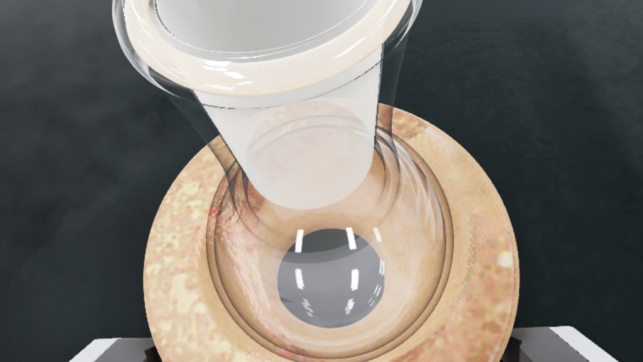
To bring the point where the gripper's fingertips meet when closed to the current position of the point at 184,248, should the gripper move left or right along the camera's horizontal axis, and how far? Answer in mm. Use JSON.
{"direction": "left", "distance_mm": 31}

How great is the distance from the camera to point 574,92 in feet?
0.600

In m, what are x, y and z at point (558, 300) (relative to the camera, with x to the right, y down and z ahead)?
(0.081, 0.041, 0.137)

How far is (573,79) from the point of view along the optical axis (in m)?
0.187

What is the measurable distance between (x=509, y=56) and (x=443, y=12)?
0.042m

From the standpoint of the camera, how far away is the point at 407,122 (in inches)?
3.91

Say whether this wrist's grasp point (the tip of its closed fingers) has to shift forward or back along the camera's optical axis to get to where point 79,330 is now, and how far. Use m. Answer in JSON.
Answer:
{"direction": "forward", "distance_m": 0.044}

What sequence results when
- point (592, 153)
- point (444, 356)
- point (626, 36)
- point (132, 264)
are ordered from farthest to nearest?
1. point (626, 36)
2. point (592, 153)
3. point (132, 264)
4. point (444, 356)

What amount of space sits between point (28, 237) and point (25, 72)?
0.089 meters

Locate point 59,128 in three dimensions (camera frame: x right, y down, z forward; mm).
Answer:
(-113, -23, 175)

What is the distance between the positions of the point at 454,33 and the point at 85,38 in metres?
0.185

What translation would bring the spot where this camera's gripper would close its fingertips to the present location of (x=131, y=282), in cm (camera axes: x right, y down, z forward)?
(-6.9, -0.4, 5.1)

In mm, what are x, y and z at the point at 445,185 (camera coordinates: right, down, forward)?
(28, 1, 91)

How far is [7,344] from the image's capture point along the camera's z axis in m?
0.131

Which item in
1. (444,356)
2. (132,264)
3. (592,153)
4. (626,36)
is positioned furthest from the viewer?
(626,36)

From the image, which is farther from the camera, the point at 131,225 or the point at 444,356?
the point at 131,225

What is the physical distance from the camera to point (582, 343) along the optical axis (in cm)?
7.6

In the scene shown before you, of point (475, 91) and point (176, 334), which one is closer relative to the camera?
point (176, 334)

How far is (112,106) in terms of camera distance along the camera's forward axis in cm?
18.1

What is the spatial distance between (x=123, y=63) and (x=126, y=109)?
0.097ft

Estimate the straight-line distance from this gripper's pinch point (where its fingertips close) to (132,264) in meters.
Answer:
0.089

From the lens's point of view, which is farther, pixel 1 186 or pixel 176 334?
pixel 1 186

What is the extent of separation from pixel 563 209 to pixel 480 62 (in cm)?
7.9

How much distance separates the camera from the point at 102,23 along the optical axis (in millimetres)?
208

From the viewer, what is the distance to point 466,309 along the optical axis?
7.7 centimetres

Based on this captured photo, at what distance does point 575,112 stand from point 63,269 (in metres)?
0.215

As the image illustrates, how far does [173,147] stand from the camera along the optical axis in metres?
0.169
